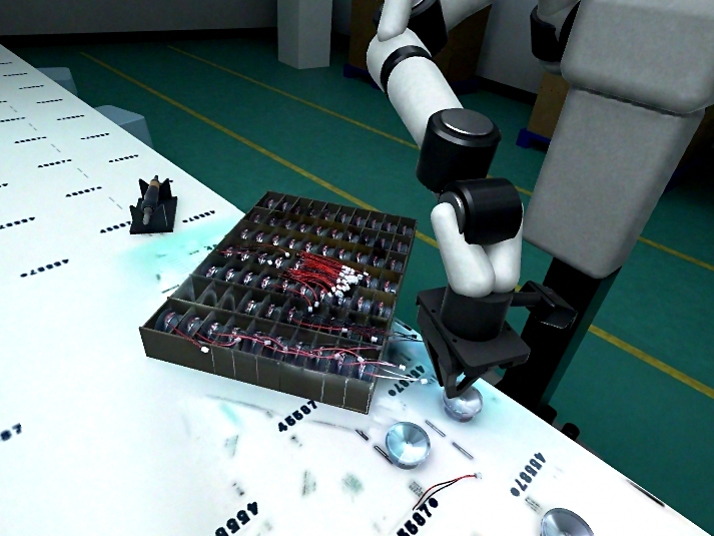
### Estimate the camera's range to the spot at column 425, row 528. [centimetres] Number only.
48.7

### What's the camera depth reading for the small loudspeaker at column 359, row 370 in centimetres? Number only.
58.9

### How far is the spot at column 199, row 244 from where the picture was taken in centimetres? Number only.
87.5

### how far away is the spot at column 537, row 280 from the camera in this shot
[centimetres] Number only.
214.1

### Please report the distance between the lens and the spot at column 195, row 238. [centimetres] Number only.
89.0

